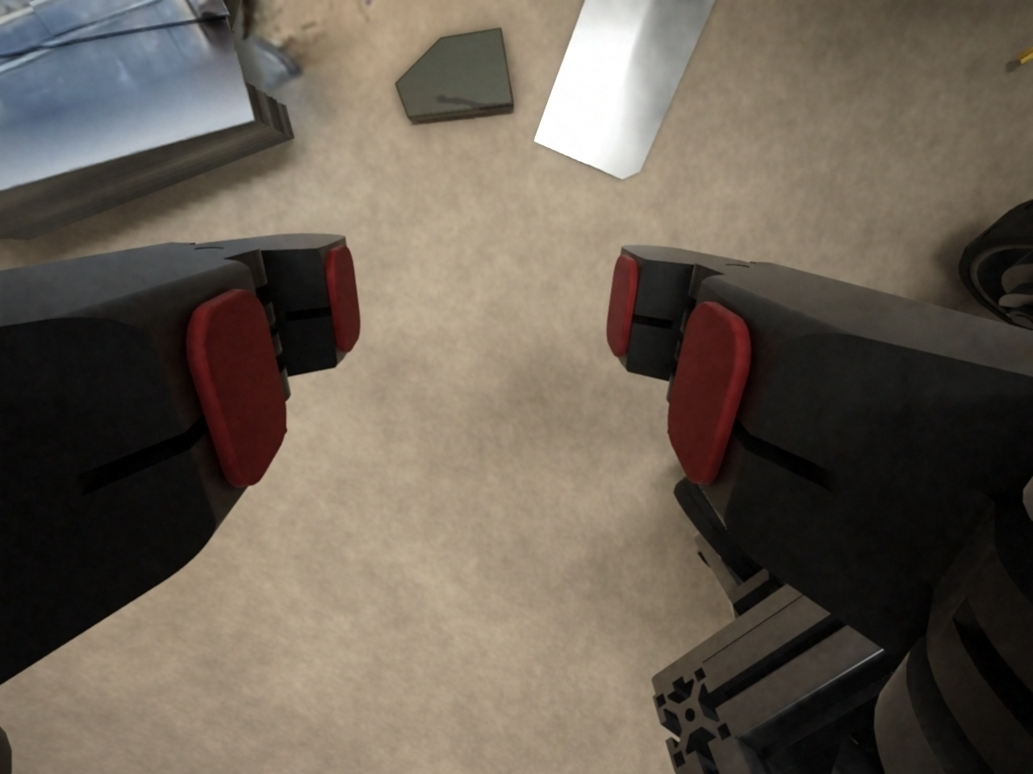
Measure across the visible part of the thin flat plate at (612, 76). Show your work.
Real span ≈ 9.7 cm
Edges: (569, 46), (674, 92)
Apparent span = √((674 − 569)² + (92 − 46)²) = 115 px
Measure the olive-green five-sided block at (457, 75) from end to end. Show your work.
Real span ≈ 9.5 cm
Edges: (395, 86), (508, 68)
Apparent span = √((508 − 395)² + (86 − 68)²) = 114 px
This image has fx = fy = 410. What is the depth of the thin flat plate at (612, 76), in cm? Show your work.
Distance = focal length × real span ÷ apparent span = 410 × 9.7 ÷ 115 = 34.6 cm
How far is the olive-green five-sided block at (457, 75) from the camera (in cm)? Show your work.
Distance = focal length × real span ÷ apparent span = 410 × 9.5 ÷ 114 = 34.2 cm
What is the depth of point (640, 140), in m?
0.359
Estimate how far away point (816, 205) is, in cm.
37.7
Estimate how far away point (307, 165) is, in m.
0.370
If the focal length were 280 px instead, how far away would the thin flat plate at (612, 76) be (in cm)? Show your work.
Distance = focal length × real span ÷ apparent span = 280 × 9.7 ÷ 115 = 23.6 cm
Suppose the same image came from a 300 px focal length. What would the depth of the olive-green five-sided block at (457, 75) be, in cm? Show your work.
Distance = focal length × real span ÷ apparent span = 300 × 9.5 ÷ 114 = 25.0 cm
